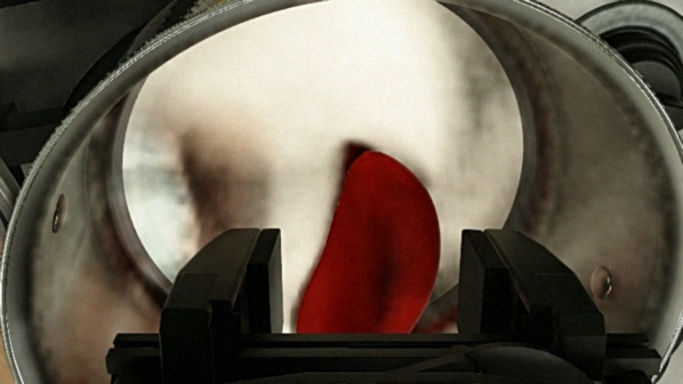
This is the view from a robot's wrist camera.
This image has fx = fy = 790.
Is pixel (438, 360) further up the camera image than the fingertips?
no
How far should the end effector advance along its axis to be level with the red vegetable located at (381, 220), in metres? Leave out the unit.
0.007
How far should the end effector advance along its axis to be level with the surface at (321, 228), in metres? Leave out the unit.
0.023
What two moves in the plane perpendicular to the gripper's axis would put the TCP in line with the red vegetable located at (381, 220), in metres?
right 0.003 / up 0.011
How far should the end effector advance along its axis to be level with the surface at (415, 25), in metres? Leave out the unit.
0.016
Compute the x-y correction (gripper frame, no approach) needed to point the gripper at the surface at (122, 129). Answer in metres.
left 0.058 / up 0.032
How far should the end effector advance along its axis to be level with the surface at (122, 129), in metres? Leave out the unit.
0.011
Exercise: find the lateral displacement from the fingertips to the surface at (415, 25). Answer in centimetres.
right 1.0
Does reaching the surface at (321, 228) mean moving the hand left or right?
left
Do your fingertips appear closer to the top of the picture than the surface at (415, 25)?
no
